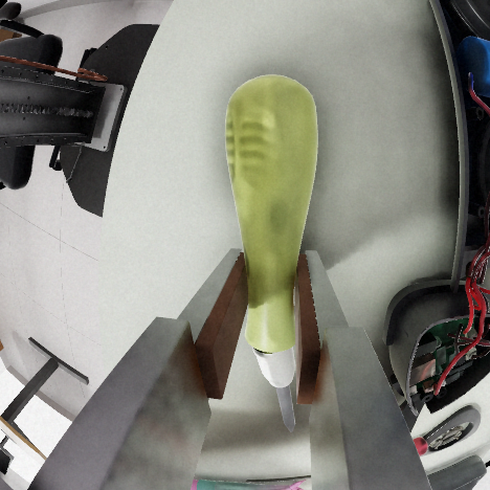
* **required TCP move to reach the black triangular ring:** right 5 inches; down 6 inches; forward 0 inches
